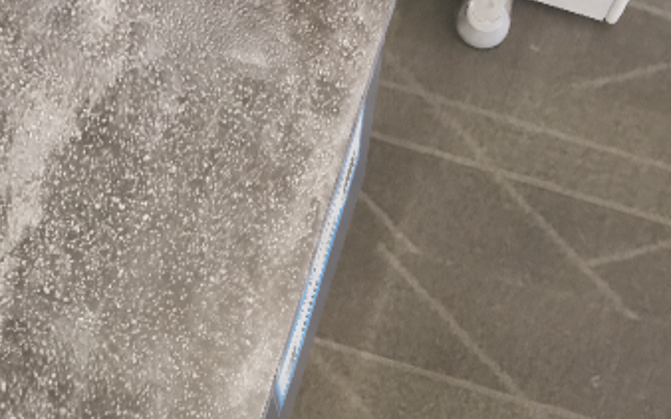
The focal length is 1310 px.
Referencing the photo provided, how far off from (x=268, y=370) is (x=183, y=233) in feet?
0.387

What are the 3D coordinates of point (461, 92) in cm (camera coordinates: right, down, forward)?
(18.3, -17.0, 190.0)

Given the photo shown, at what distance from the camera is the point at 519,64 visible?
191.2 centimetres

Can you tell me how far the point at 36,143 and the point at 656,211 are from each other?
1.117 metres

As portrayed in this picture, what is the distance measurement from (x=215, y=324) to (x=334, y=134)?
167 mm

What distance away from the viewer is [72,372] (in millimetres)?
934

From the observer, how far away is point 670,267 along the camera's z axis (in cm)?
184.1

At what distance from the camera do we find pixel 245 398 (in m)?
0.932

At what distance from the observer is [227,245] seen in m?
0.959

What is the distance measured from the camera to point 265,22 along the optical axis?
1.002m

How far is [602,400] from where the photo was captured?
179.4 cm

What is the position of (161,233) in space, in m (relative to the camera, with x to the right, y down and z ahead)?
(-0.125, 0.017, 0.960)

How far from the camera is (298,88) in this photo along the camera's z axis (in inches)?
38.95

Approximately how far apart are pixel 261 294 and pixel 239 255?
33 millimetres

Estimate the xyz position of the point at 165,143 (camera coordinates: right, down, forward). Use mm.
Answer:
(-124, -48, 977)

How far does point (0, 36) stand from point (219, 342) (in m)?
0.282

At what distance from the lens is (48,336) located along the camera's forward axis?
94.0 cm
